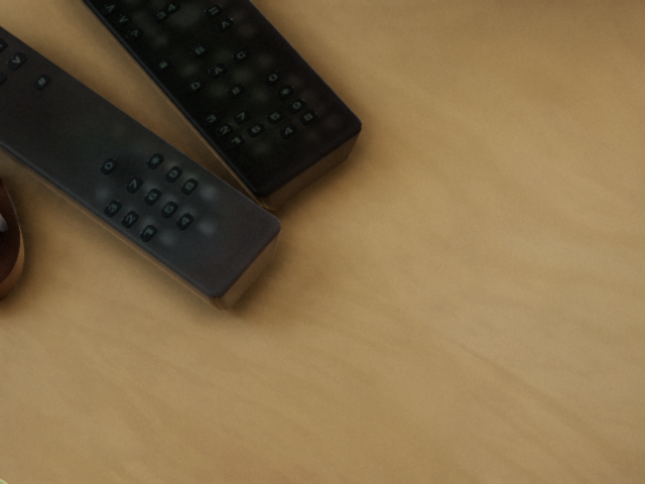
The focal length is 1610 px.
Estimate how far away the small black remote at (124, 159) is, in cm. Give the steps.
Real size ~ 4.5 cm
Edge pixels: (86, 214), (147, 127)
Size in pixels = sqrt((147 - 86)**2 + (214 - 127)**2) = 106 px
Distance = focal length * real size / size in pixels = 1610 * 4.5 / 106 = 68.3 cm
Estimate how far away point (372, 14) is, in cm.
72.6
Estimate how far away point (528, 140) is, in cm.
70.2
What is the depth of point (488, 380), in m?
0.652
